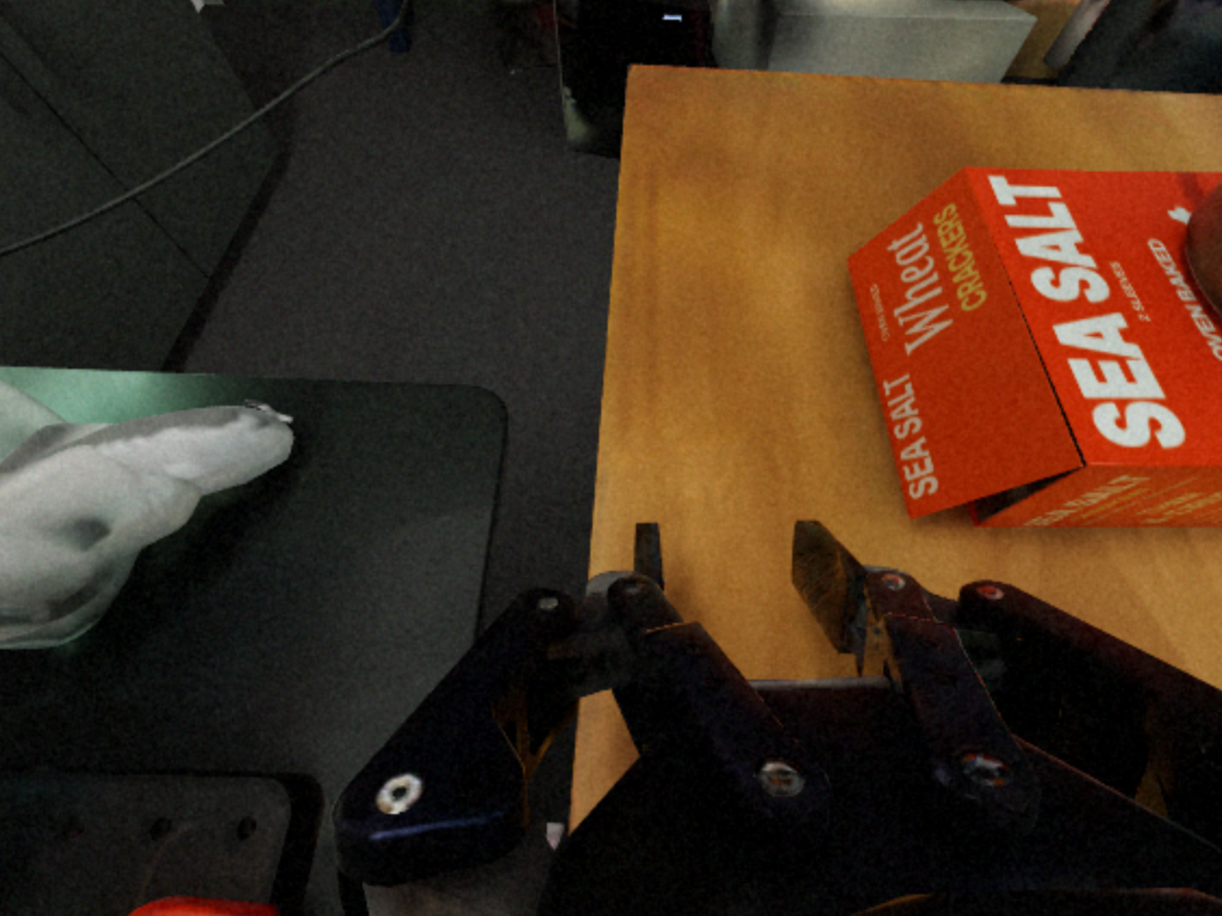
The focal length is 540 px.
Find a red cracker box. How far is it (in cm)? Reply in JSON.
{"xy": [1042, 341], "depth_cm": 18.3}
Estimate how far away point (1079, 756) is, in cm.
9.8
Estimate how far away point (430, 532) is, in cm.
21.0
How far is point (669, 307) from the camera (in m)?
0.261
